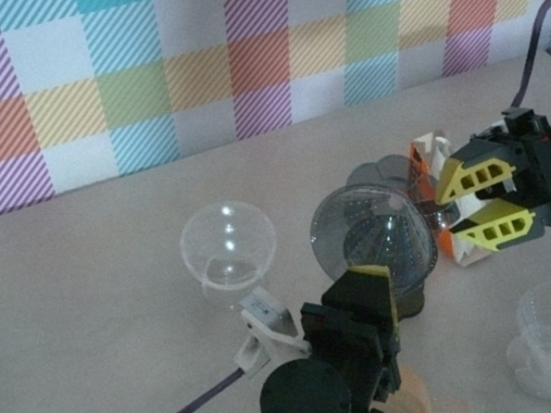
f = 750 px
* **distance camera to the clear dripper at pixel [550, 324]:** 0.81 m
* **point [514, 229] distance from viewpoint:** 0.59 m
* **the grey dripper at pixel [361, 238] vs point [150, 180] closest:** the grey dripper at pixel [361, 238]
* **depth to the clear glass vessel at pixel [239, 252]:** 0.82 m
* **the clear glass vessel at pixel [239, 252] distance from the grey dripper at pixel [361, 238]:** 0.20 m
* **point [90, 73] depth estimate:** 0.93 m
